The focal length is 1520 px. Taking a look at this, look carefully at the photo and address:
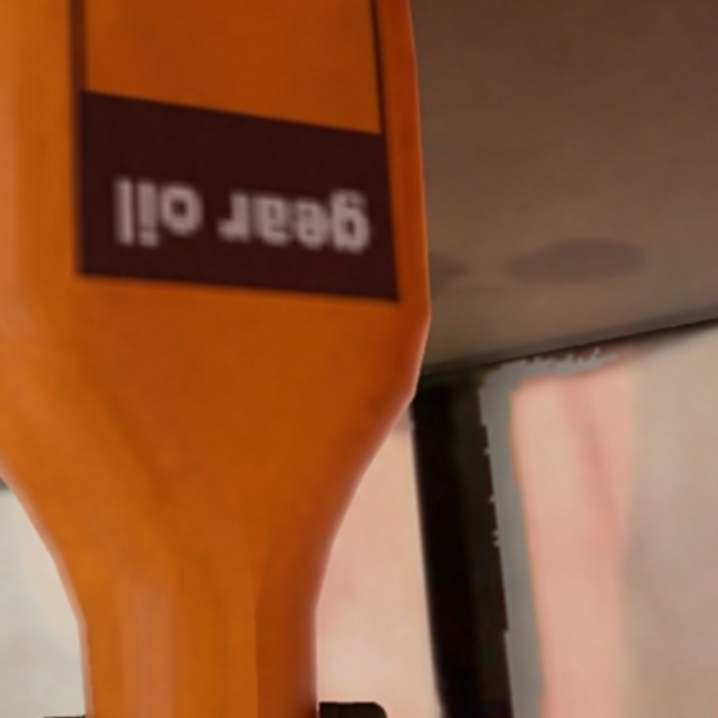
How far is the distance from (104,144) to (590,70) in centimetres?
18.9

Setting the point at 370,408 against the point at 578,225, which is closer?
the point at 370,408

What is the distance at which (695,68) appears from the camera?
0.322m

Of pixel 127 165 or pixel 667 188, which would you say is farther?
pixel 667 188

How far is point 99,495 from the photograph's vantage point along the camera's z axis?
5.86 inches

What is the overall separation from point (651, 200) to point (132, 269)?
275mm

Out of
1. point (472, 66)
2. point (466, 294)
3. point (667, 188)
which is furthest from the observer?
point (466, 294)

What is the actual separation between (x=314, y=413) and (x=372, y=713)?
31mm

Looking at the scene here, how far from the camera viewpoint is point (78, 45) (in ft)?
0.495

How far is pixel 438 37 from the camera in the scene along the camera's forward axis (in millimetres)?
299

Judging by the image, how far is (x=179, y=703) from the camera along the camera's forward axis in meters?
0.148

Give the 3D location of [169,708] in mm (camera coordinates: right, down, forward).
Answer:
(-18, 34, 148)

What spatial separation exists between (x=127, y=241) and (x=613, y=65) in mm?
192

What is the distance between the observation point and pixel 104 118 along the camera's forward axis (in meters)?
0.151

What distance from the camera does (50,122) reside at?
0.148 m

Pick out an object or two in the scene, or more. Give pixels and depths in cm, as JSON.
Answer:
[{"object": "orange bottle", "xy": [174, 256], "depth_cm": 15.2}]

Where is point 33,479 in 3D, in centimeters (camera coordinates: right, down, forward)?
(-3.3, 1.2, 15.2)

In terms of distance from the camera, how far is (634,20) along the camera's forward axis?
29.8 centimetres
